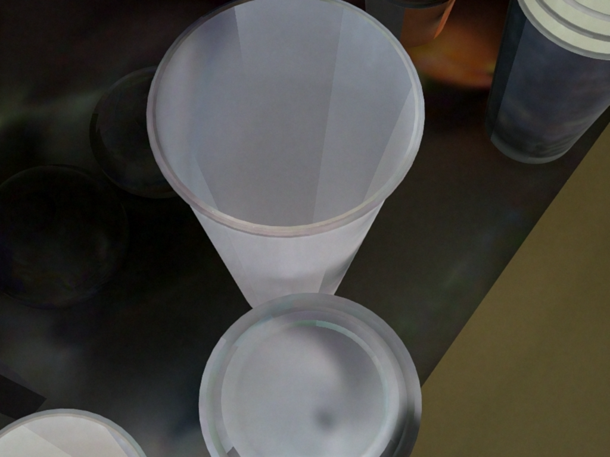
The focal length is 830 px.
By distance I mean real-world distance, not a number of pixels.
Question: How far does the spot at [190, 155] sit from the spot at [167, 177]?
Answer: Around 6.8 cm.

Question: How far does the spot at [360, 434] sit from the spot at [165, 166]?
Answer: Around 13.3 cm.

Question: How far does the spot at [560, 127] sit from the spot at [103, 198]?
Answer: Around 27.4 cm.

Question: closer to camera: the spot at [609, 59] or the spot at [360, 434]?
Answer: The spot at [360, 434].

